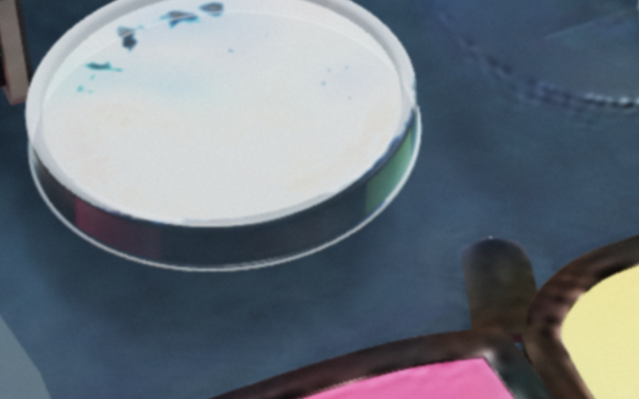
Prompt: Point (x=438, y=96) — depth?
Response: about 59.0 centimeters

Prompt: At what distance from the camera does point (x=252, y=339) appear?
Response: about 51.9 centimeters

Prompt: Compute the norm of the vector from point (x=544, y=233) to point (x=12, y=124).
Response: about 16.4 centimeters

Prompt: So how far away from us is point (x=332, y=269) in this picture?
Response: about 53.7 centimeters

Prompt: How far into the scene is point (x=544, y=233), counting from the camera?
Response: about 54.7 centimeters

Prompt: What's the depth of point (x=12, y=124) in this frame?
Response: about 58.1 centimeters

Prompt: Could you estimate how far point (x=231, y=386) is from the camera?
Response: about 50.7 centimeters

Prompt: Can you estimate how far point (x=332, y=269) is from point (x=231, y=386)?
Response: about 5.0 centimeters

